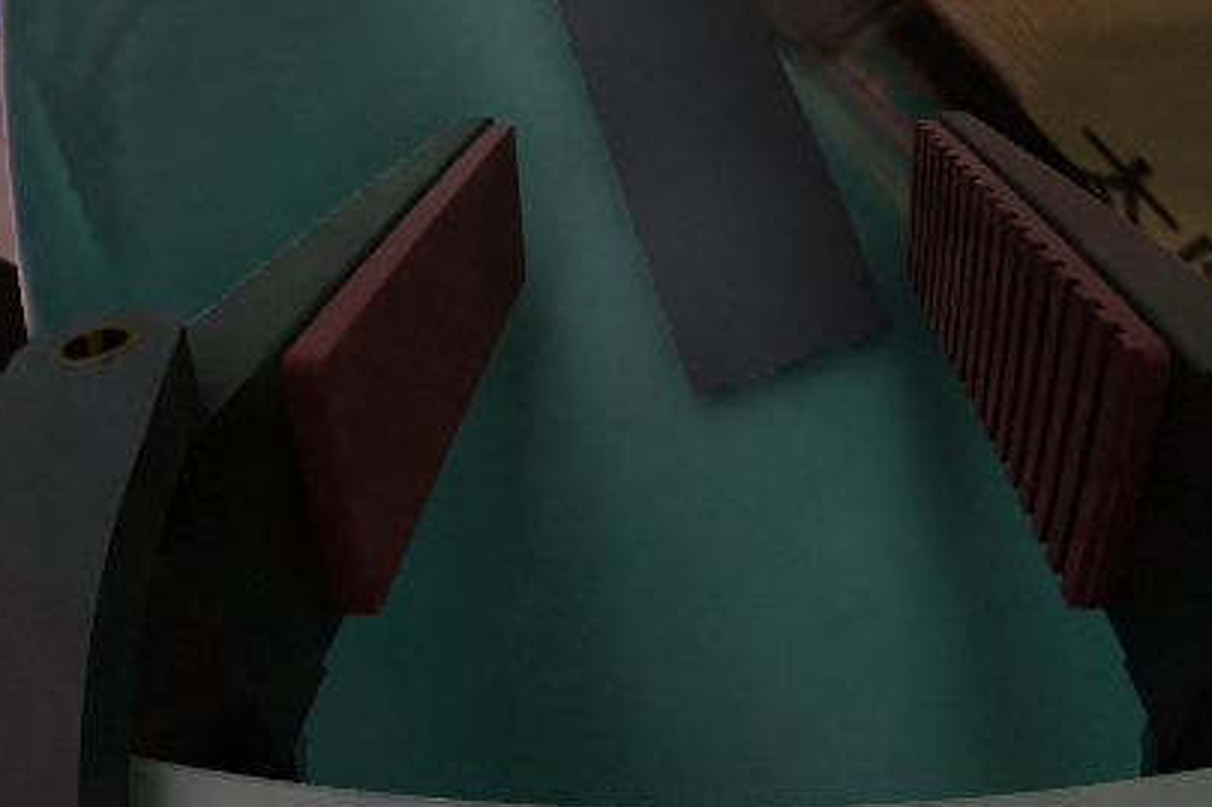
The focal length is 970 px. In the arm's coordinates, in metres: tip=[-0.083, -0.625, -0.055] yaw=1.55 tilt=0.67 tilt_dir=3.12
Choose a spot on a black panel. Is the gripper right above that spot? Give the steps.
Black panel: pixel (721, 262)
Where the gripper would land: (714, 244)
Offset right in the image ≈ 0.001 m
Offset up in the image ≈ -0.003 m
Image right, in the arm's axes = (cos(yaw), sin(yaw)) = (cos(1.55), sin(1.55)) = (0.021, 1.000)
Image up, in the arm's axes = (-sin(yaw), cos(yaw)) = (-1.000, 0.021)
Move = offset right * image right + offset up * image up = 0.001 * (0.021, 1.000) + (-0.003) * (-1.000, 0.021) = (0.003, 0.001) m
New position = tip + move = (-0.083, -0.625) + (0.003, 0.001) = (-0.080, -0.624) m
Distance to move = sqrt(0.003^2 + 0.001^2) = 0.003 m
Lined up (within 0.02 m)? 0.003 < 0.02, so yes
